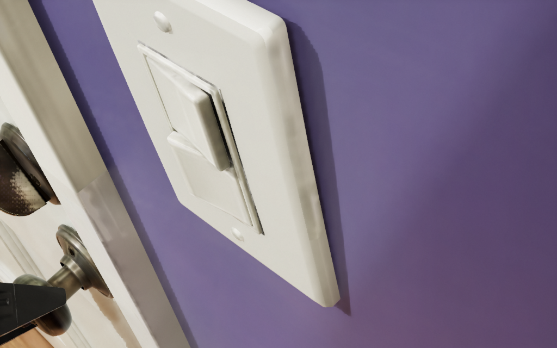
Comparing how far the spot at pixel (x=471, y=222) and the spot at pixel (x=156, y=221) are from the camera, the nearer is the spot at pixel (x=471, y=222).
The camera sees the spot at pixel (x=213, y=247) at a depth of 0.346 m.
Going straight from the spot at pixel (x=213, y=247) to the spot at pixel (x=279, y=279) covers 0.047 m.
